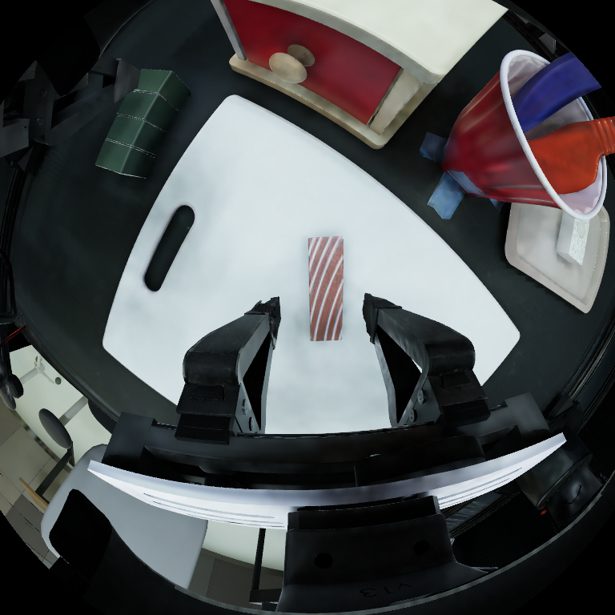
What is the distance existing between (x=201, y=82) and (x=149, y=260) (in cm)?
16.4

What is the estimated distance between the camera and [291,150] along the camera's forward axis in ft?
0.52

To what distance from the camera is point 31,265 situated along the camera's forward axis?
0.19 meters

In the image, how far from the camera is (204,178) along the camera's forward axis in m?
0.17

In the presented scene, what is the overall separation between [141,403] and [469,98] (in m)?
0.47

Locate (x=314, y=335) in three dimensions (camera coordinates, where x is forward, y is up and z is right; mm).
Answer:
(189, -21, 5)

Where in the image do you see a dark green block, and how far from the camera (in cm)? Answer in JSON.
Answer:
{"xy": [147, 142], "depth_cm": 14.1}

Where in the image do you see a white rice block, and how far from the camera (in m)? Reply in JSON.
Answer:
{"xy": [576, 232], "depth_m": 0.148}

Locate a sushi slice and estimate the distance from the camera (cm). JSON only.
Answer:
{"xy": [163, 117], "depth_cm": 13.9}

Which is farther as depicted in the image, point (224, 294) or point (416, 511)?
point (224, 294)

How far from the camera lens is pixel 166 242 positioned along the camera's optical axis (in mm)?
186

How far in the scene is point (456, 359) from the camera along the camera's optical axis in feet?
0.24

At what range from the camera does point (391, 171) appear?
0.555ft

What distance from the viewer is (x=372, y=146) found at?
0.520ft

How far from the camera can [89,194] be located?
0.553 feet

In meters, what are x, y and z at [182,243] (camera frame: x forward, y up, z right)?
(0.186, 0.053, -0.103)

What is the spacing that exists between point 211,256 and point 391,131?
16.8 cm

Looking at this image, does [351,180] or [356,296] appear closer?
[351,180]

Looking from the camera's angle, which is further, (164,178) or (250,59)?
(164,178)

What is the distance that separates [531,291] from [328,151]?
0.24 m

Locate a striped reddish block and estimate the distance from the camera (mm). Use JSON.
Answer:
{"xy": [323, 315], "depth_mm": 184}
